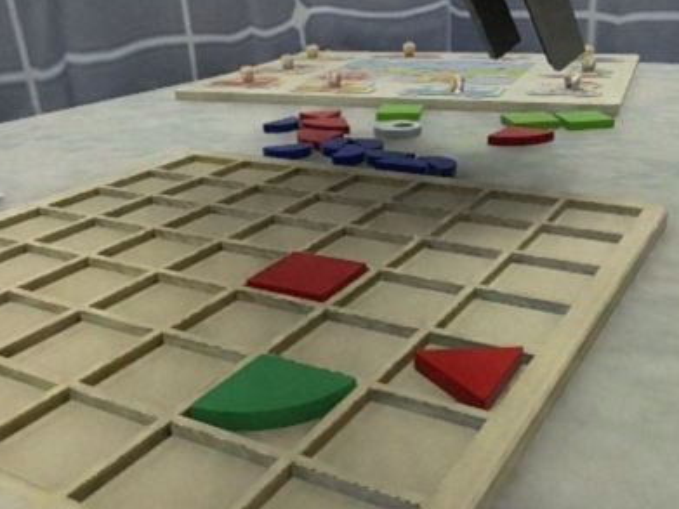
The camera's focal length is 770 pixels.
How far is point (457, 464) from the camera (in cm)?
13.6
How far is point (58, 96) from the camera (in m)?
0.526
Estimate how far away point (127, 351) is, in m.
0.179
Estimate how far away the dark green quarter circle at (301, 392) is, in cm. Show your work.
Actual span ≈ 3.0 cm
Opposite edges: (208, 392), (352, 392)
Apparent span = 352 - 208 = 144 px
Distance from the camera = focal length · actual span / apparent span = 770 · 3.0 / 144 = 16.0 cm
